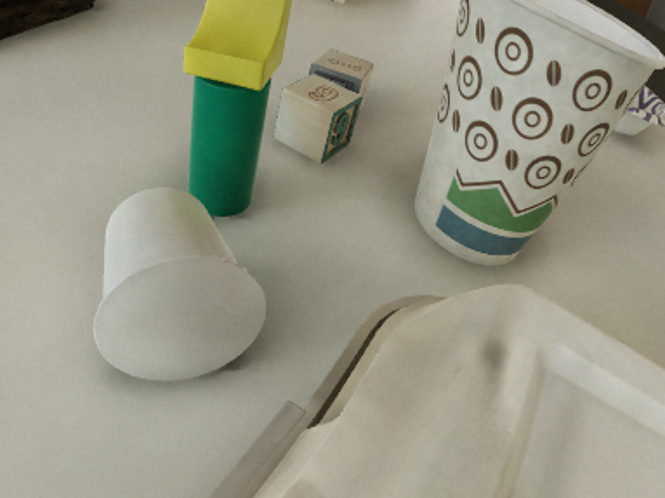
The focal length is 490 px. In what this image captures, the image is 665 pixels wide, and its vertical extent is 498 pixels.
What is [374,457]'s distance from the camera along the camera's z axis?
70 millimetres

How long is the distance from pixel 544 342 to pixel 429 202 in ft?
0.454

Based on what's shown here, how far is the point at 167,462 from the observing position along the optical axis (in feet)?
0.411

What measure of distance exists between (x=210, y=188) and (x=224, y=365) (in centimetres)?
7.2

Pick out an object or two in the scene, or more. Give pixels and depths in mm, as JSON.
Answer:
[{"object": "small white cylinder", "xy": [174, 328], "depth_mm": 130}, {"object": "yellow block", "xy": [254, 13], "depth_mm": 157}, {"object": "white paper cup", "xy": [554, 115], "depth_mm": 156}, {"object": "green block", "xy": [233, 139], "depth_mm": 174}]

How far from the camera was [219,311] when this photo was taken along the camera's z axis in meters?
0.133

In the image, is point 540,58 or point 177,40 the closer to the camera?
point 540,58

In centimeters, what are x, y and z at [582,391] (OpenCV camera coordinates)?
(4.8, 2.6, 8.2)

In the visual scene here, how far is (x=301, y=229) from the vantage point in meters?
0.207

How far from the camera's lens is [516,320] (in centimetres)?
8.7

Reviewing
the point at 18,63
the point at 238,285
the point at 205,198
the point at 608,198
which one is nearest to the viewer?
the point at 238,285

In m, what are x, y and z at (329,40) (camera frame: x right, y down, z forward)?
(0.001, -0.167, 0.373)

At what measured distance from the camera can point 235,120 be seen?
168mm

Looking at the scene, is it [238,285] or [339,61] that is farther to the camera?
[339,61]

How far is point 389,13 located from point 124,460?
482mm

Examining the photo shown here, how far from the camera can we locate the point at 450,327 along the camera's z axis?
92 millimetres

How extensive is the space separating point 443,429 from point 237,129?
0.134 meters

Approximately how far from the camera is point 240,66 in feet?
0.506
